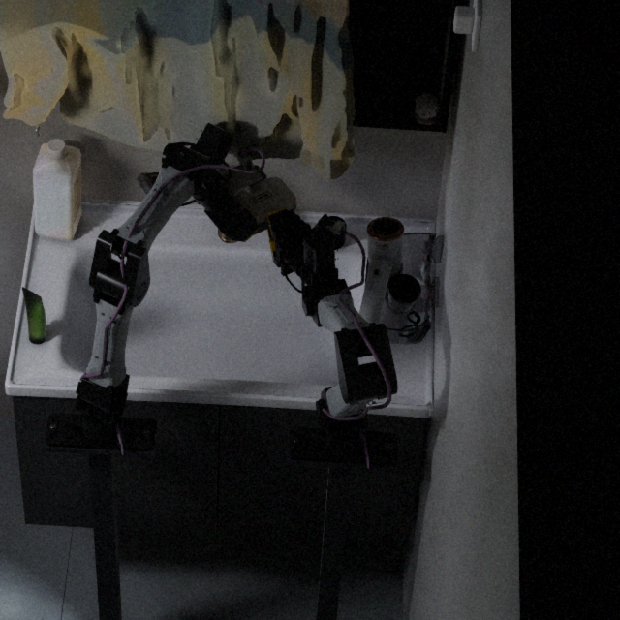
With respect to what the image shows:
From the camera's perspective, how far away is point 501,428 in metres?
2.992

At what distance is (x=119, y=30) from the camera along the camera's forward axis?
4.066m

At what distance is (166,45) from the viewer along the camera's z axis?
13.573 ft

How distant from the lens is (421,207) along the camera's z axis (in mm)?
4670

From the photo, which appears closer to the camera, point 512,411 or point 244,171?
point 512,411

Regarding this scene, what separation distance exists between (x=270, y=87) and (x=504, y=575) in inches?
61.70

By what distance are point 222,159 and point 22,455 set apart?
792 mm

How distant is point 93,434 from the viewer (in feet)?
14.050

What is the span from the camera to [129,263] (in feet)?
13.203

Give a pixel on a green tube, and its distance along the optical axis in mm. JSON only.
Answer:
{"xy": [37, 308], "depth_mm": 4382}

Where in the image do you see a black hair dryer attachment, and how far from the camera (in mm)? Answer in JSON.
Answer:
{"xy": [406, 280], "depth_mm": 4455}

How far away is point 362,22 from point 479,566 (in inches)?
54.75

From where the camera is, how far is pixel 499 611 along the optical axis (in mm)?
2869

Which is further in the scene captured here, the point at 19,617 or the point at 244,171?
the point at 19,617

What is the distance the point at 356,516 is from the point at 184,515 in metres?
0.357

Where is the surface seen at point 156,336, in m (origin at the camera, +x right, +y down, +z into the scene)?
(-0.312, 0.054, 4.654)

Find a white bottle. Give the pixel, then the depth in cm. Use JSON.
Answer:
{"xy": [58, 203], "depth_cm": 453.6}

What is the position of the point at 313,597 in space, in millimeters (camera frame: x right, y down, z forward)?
(7, 634, 5058)

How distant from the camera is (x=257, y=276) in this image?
467.6 centimetres

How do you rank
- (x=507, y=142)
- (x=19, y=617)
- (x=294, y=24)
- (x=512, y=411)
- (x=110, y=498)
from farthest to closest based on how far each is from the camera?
(x=19, y=617), (x=110, y=498), (x=294, y=24), (x=507, y=142), (x=512, y=411)

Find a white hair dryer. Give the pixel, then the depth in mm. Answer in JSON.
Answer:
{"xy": [385, 264], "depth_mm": 4393}
